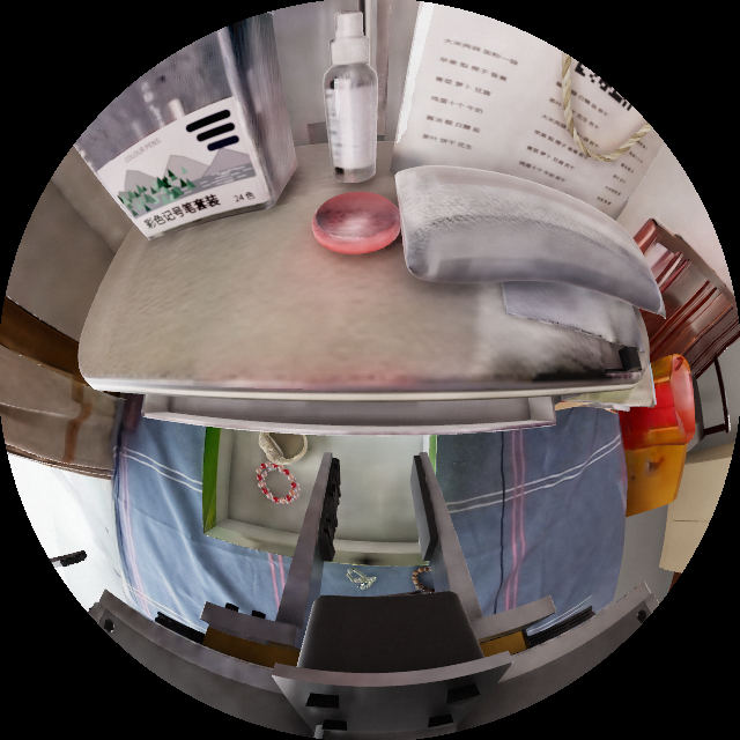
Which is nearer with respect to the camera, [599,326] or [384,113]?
[599,326]

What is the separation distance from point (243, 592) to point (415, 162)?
562 millimetres

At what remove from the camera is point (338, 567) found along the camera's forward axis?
0.278 m

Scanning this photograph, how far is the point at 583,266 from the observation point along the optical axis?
0.341 feet

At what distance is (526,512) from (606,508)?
0.696ft

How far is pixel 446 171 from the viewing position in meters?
0.109

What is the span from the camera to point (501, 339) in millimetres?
114

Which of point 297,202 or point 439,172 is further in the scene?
point 297,202

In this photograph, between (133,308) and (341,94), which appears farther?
(133,308)

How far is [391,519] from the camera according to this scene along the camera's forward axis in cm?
29.9

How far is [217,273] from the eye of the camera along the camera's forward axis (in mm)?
128

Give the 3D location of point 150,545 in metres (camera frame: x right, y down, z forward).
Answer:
(-0.393, 0.314, 0.261)

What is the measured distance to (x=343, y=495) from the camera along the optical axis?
0.310 m

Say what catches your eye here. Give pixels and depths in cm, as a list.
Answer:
- spray bottle [345,133]: 11.2 cm
- grey pouch [501,215]: 9.7 cm

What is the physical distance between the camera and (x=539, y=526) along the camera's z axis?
0.275 meters

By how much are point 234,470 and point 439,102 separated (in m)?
0.456

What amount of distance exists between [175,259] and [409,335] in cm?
17.3

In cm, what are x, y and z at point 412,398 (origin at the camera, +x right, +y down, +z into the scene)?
(1.9, 1.3, 11.3)
